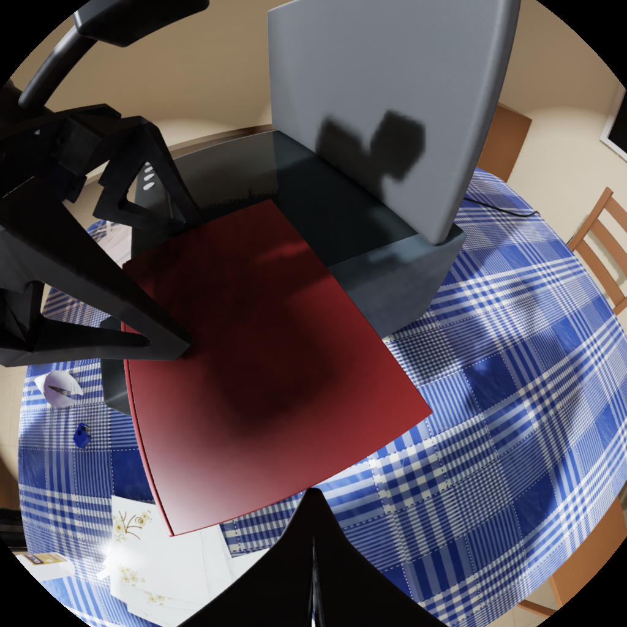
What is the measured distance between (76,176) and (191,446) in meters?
0.162

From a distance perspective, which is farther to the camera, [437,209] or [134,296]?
[437,209]

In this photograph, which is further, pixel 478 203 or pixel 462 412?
pixel 478 203

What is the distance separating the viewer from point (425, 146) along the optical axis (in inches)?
5.83

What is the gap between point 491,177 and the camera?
2.026 feet

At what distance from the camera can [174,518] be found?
6.3cm

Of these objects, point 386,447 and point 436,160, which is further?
point 386,447

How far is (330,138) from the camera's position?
24.1 cm

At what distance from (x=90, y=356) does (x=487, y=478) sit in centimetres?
36.1

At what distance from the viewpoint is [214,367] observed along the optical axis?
9.6cm

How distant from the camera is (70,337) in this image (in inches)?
2.55

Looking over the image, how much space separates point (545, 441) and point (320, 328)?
1.219ft

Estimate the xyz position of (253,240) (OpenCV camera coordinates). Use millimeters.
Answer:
(-32, -39, 135)

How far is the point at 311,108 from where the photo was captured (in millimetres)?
240

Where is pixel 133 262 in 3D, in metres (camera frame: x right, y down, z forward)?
(-0.110, -0.031, 0.133)

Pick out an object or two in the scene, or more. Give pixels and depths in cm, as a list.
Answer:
- chair (604, 239): 54.7 cm
- red notebook (272, 354): 9.8 cm

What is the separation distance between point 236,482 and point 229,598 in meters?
0.053

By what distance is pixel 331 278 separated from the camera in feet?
0.387
